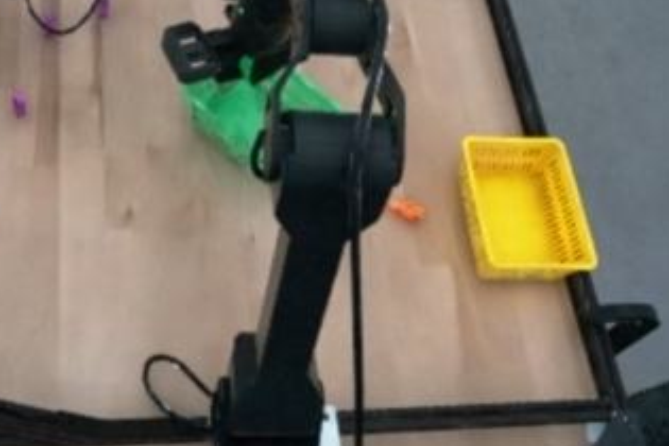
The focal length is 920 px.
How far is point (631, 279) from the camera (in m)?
1.951
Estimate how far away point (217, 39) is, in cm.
85.3
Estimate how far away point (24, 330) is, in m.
0.891
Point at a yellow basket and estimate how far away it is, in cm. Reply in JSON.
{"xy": [508, 228], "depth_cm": 100.6}
